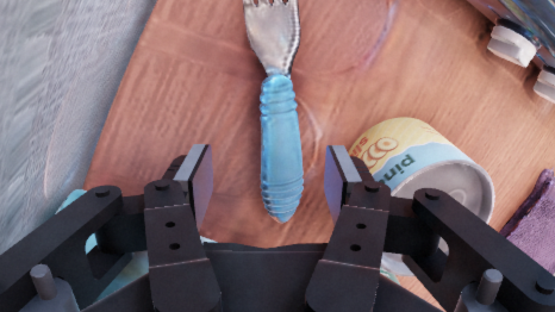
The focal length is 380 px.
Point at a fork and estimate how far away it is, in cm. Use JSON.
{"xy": [279, 118], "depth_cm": 17.6}
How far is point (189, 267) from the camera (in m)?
0.07
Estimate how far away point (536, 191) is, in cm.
22.7
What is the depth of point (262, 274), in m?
0.08
